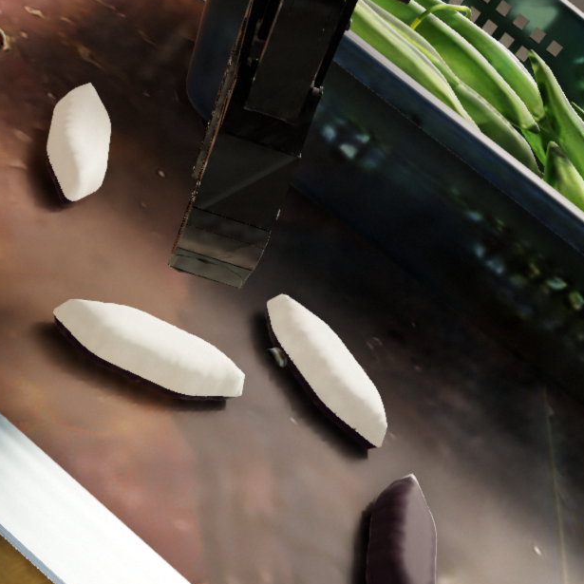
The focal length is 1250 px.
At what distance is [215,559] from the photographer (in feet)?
1.36

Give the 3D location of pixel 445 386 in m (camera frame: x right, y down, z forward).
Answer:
(0.069, 0.043, 0.563)

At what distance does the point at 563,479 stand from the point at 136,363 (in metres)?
0.22

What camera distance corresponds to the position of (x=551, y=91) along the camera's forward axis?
64.8 cm

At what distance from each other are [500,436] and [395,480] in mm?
93

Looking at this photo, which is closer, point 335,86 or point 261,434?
point 261,434

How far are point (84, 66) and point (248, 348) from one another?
167 mm

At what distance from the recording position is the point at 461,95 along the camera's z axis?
2.037 feet

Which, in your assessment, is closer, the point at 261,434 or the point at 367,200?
the point at 261,434

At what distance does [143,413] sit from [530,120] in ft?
0.96

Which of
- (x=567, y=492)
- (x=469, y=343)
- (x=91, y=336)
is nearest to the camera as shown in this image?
(x=91, y=336)

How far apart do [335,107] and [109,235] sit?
0.13 m

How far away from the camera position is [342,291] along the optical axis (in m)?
0.57

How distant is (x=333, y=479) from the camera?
47.7 centimetres

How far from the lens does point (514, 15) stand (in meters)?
0.75

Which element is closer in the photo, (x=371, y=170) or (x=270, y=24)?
(x=270, y=24)

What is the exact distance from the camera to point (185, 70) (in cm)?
62.9

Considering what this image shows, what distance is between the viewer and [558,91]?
0.65 meters

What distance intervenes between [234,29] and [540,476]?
24.3 centimetres

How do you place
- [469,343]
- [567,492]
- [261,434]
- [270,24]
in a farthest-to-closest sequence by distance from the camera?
[469,343] > [567,492] > [261,434] > [270,24]

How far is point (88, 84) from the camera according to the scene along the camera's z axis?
54.0 cm

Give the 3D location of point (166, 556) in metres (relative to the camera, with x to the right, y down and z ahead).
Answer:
(-0.041, 0.086, 0.404)

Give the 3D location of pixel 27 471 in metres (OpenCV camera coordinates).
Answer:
(-0.081, 0.055, 0.382)
